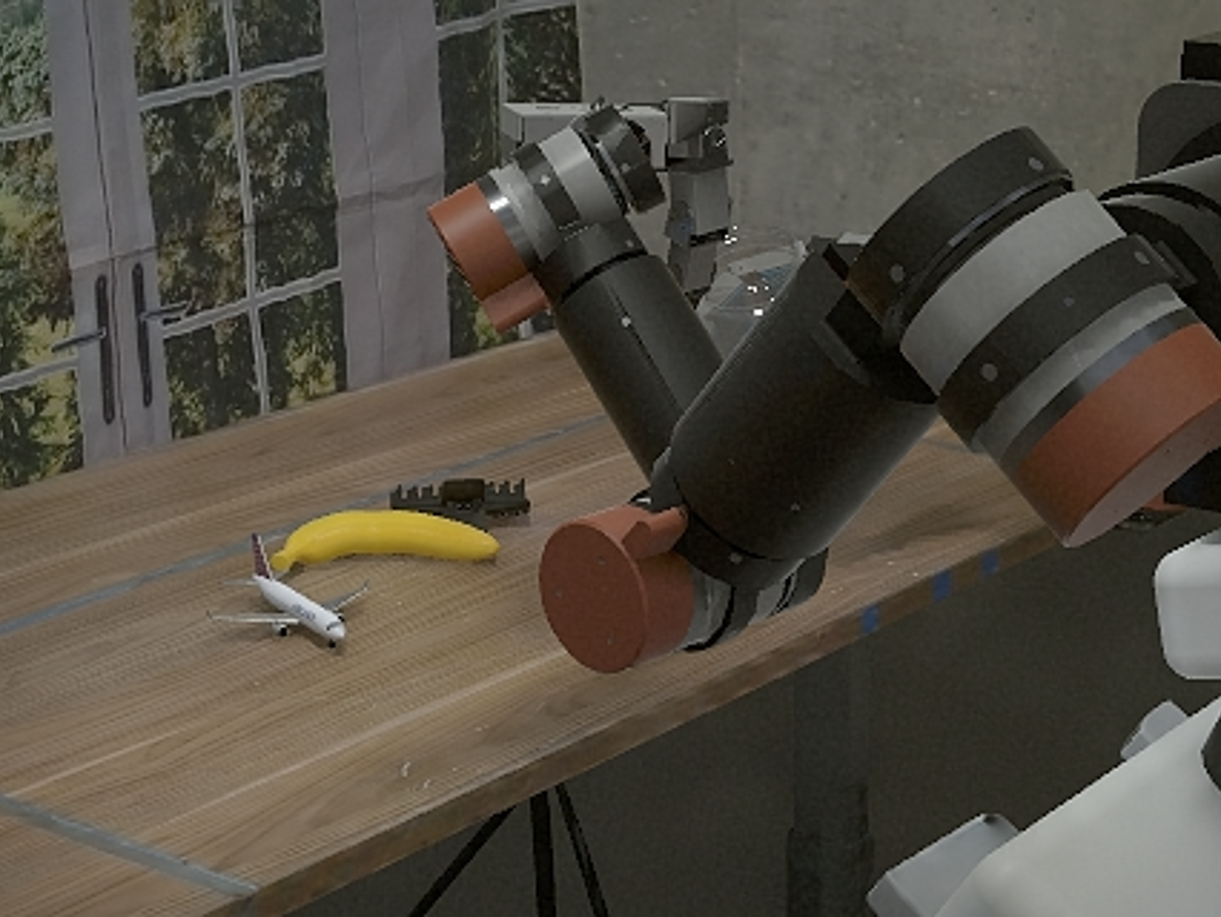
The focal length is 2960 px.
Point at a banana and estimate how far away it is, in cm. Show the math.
Pixel: (365, 528)
Endpoints: (287, 541), (483, 532)
Span in the image = √((483 - 287)² + (541 - 532)²) = 196 px
True span ≈ 14.9 cm
Depth = focal length · true span / span in the image = 2960 · 14.9 / 196 = 225.0 cm
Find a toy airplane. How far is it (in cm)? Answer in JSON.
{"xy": [328, 617], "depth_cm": 206.1}
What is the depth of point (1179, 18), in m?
2.603
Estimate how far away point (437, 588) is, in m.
2.195
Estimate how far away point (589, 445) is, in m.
2.578
